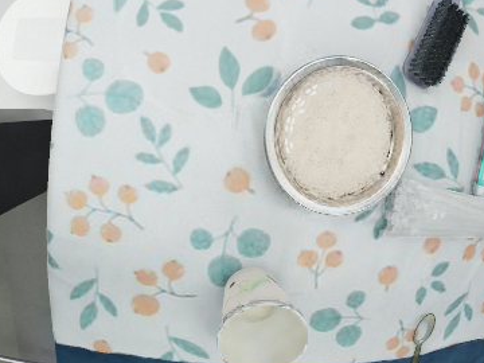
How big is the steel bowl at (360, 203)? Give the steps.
True span ≈ 13.4 cm
Edge pixels: (338, 55), (338, 216)
Span in the image = 216 - 55 = 161 px
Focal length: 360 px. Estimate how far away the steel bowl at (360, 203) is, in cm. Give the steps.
Distance = focal length · true span / span in the image = 360 · 13.4 / 161 = 30.0 cm
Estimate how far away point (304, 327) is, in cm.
25.8
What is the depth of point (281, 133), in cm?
29.5
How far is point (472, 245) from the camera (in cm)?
34.4
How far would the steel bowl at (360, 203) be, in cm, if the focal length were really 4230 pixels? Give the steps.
Distance = focal length · true span / span in the image = 4230 · 13.4 / 161 = 352.1 cm
